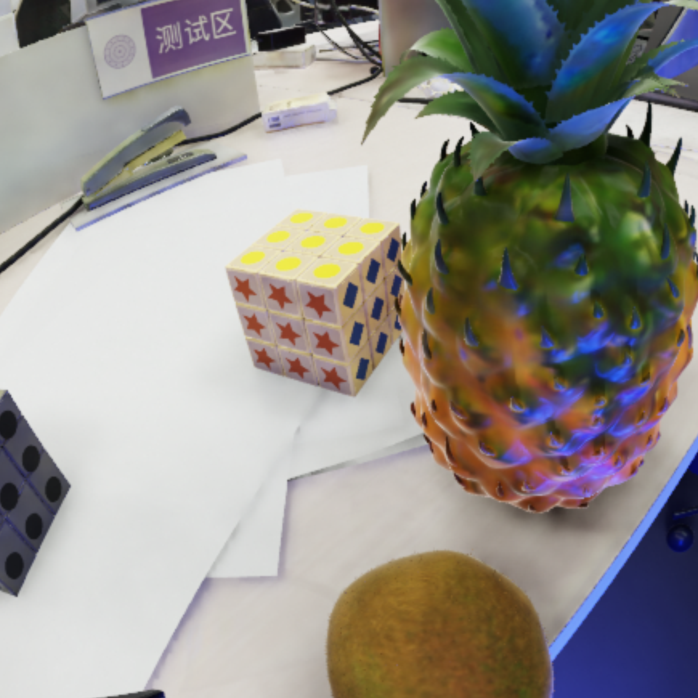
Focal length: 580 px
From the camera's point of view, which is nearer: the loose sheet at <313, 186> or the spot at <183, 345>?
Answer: the spot at <183, 345>
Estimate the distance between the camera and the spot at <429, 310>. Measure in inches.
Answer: 5.9 in
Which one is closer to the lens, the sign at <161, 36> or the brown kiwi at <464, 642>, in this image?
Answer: the brown kiwi
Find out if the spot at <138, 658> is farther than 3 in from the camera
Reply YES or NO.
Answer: YES
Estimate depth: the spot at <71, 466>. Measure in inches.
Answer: 9.7 in
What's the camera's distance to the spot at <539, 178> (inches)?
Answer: 5.2 in
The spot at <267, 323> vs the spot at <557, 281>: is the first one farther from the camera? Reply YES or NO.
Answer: YES
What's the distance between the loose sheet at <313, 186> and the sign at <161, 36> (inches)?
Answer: 11.0 in
